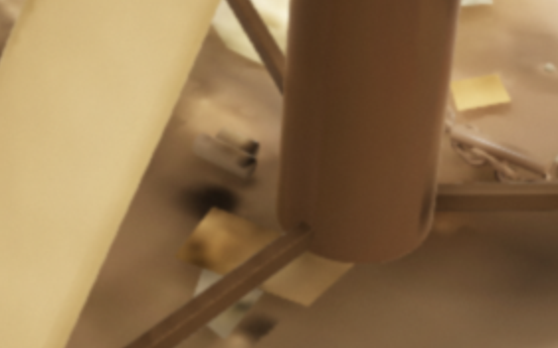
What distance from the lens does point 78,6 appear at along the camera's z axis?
0.279 metres

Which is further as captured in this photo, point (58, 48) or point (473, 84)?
point (473, 84)

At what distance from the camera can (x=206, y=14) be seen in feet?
0.893

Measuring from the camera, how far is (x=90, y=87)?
0.276 metres

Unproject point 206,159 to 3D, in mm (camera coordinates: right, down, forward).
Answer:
(-18, -4, 421)

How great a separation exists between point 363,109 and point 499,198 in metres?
0.055

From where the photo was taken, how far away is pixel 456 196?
1.249 feet

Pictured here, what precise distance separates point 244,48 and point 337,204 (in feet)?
0.358

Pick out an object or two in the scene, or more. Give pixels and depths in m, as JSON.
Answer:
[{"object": "small golden-yellow square", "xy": [495, 93], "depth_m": 0.448}]

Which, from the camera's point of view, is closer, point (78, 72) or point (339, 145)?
point (78, 72)

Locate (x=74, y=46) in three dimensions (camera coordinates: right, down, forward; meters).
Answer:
(-0.034, -0.021, 0.278)

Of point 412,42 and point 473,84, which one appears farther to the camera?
point 473,84

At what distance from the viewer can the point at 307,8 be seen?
338mm

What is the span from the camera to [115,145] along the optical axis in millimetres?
275

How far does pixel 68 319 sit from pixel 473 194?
0.130 metres

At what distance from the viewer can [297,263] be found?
0.386m

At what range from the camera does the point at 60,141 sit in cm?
27.9
